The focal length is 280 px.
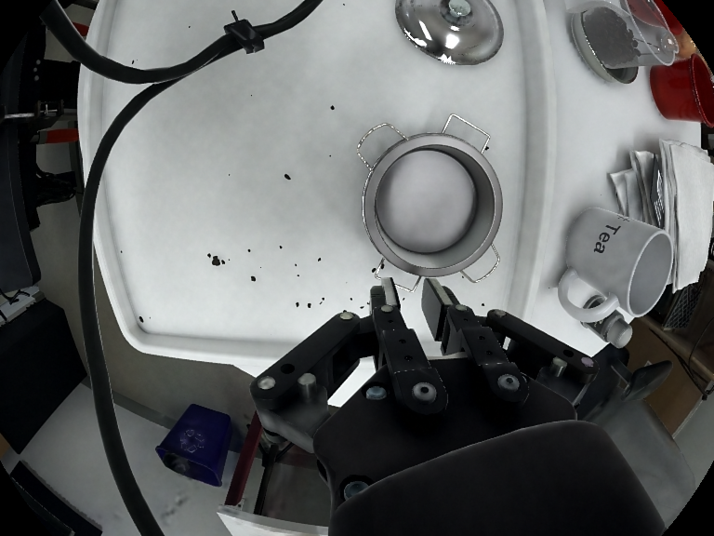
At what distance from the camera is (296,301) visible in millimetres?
250

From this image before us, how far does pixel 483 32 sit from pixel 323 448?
0.277m

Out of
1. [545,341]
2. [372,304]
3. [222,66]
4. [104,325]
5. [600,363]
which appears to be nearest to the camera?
[545,341]

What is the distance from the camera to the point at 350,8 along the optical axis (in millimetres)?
158

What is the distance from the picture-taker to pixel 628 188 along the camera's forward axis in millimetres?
188

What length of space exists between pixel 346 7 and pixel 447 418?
0.270 metres

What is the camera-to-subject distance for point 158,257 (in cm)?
23.4

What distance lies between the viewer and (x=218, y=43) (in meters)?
0.074

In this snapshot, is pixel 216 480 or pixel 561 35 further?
pixel 216 480

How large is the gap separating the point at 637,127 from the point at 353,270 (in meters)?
0.378

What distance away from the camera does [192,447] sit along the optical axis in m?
1.028

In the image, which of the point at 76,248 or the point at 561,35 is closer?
the point at 561,35

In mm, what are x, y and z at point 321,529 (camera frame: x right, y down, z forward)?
(-97, 707, 516)

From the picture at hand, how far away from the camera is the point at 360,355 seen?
12.0 centimetres

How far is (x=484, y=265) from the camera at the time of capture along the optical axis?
0.775ft

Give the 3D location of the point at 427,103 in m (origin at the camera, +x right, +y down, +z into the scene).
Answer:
(0.055, -0.129, 0.188)

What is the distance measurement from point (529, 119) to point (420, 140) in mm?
115
